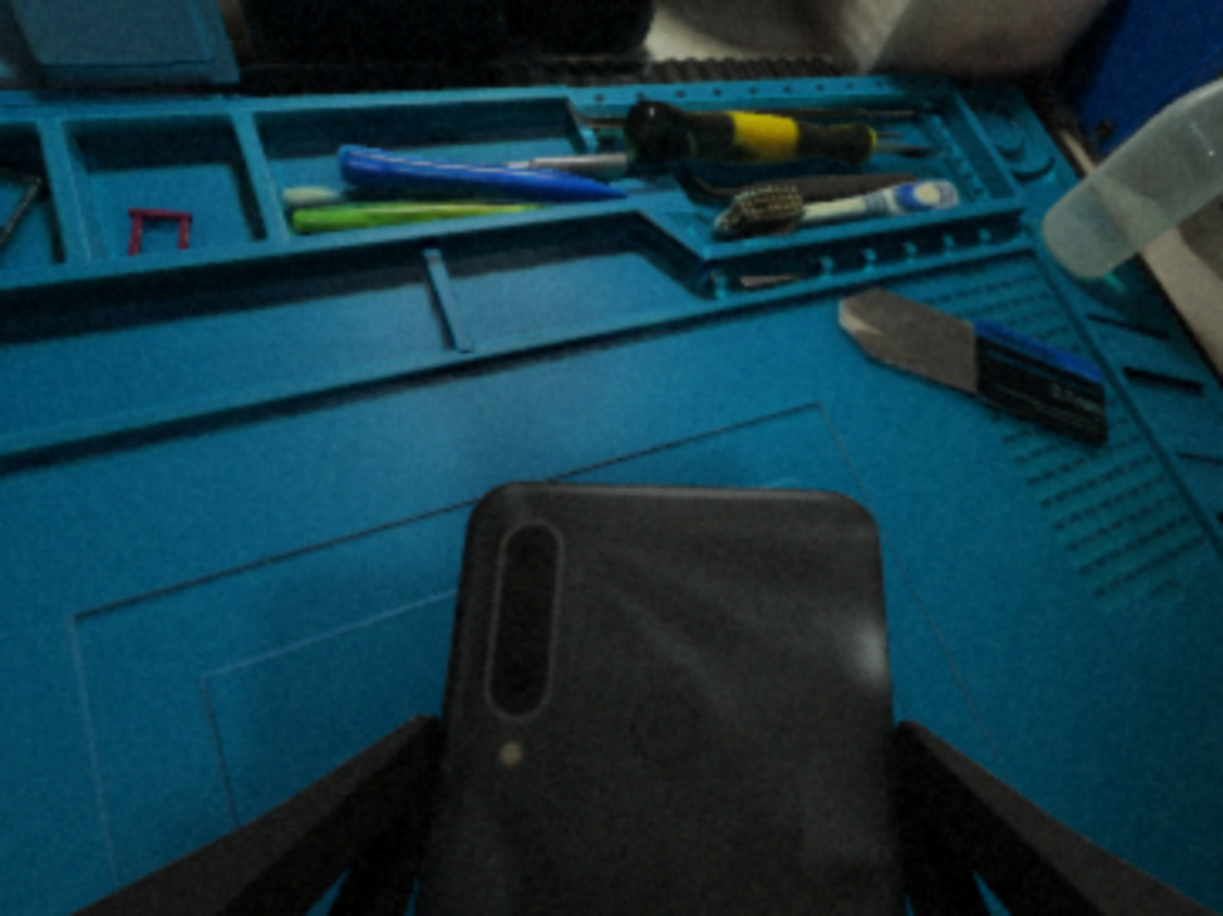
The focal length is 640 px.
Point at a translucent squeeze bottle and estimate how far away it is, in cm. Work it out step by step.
Location: (1123, 210)
Edges: (1138, 131), (1202, 208)
Span in pixels = √((1202 − 1138)² + (208 − 131)²) = 100 px
Real span ≈ 3.6 cm
Distance = focal length × real span / span in pixels = 640 × 3.6 / 100 = 23.0 cm
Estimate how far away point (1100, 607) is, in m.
0.21
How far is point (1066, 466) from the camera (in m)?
0.23
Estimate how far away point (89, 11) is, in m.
0.15
